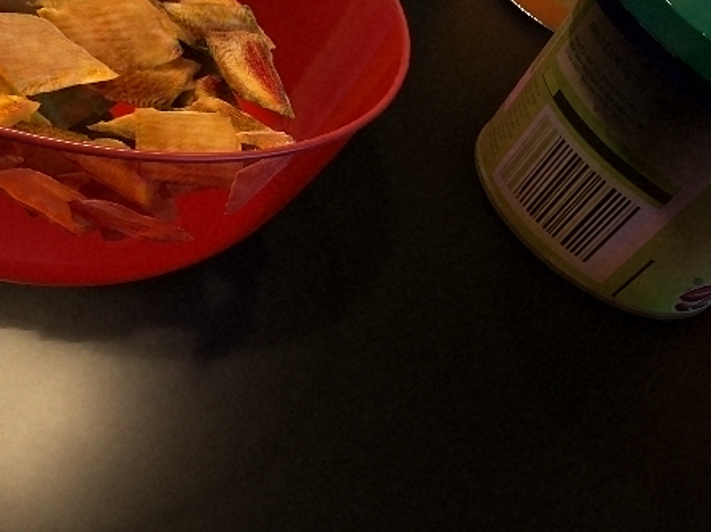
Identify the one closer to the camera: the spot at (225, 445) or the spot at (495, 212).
spot at (225, 445)
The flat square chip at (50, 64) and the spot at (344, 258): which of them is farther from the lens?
spot at (344, 258)
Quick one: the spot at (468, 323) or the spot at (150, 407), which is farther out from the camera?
spot at (468, 323)
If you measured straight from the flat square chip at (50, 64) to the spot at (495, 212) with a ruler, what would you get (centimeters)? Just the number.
11.5
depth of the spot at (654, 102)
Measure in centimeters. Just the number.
16.4
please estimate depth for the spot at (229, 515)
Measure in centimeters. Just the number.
11.9
